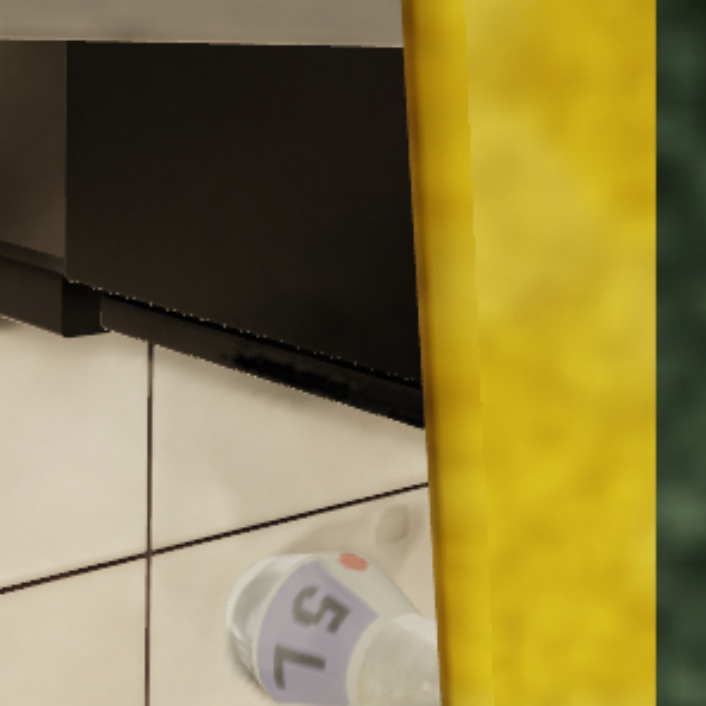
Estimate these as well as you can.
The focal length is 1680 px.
Prompt: Not the pixel distance, the real one: how far is the spot at pixel (374,533) from the big clear bottle at (310,631)?
Response: approximately 0.24 meters

Prompt: Does the spot at pixel (704,181) fall at a range of less than 0.08 meters from the camera? True or false?
Response: false

Prompt: Depth-wise, which is further back, the big clear bottle at (310,631) or the spot at pixel (700,146)?
Response: the big clear bottle at (310,631)

Prompt: From this vantage point, how far off is the spot at pixel (200,457)?
Response: approximately 1.47 meters

